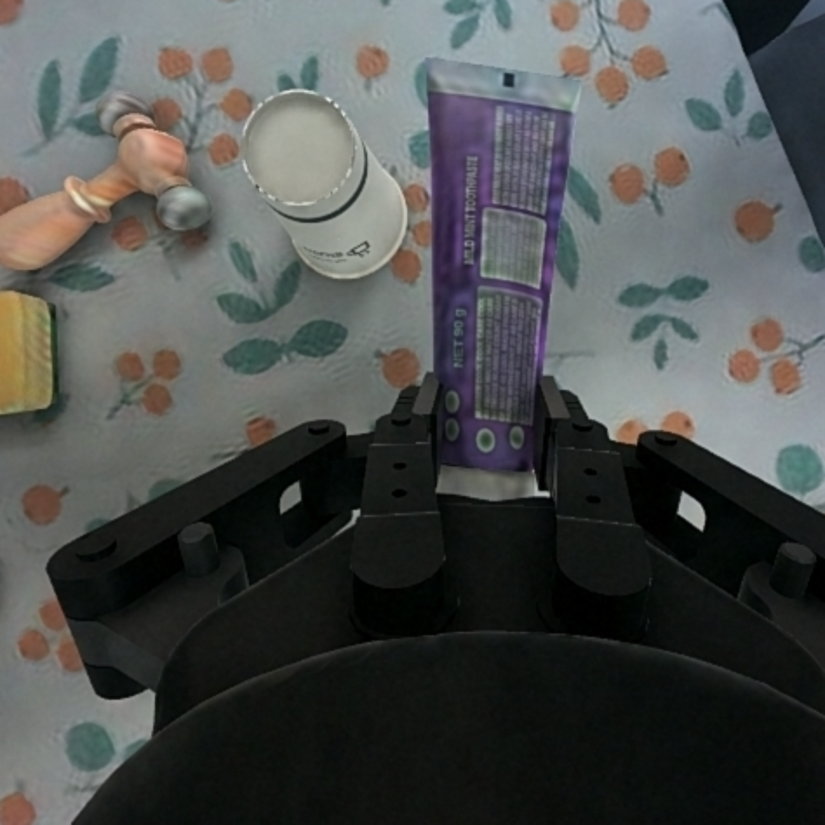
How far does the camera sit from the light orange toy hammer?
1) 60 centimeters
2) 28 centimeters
2
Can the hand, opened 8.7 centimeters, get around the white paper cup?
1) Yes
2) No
1
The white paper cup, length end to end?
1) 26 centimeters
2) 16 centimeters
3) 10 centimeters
3
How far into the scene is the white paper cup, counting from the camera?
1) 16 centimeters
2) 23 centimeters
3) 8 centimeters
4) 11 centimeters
2
